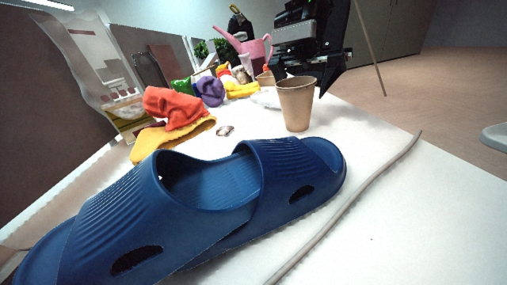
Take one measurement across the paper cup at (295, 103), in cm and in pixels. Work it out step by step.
Physical size ≈ 12.3 cm
Opposite edges: (295, 76), (295, 132)
Apparent size = 132 − 76 = 56 px
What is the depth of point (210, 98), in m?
0.589
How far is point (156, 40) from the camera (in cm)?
92.5
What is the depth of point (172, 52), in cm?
107.6
